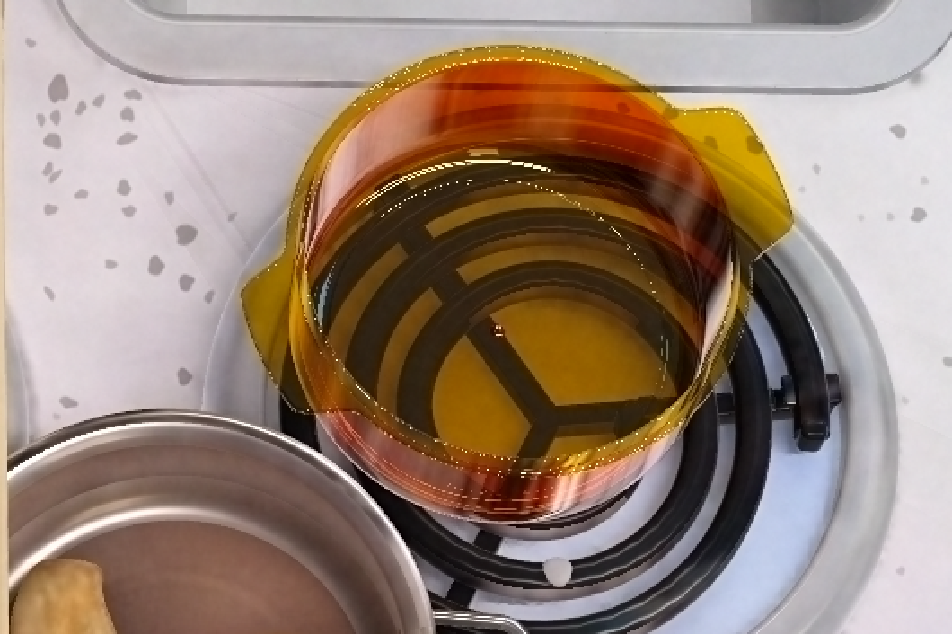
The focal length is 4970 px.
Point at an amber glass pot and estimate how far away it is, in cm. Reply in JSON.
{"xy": [528, 334], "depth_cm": 94.0}
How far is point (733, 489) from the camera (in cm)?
93.4
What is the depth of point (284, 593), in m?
0.924
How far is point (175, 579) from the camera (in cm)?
92.5
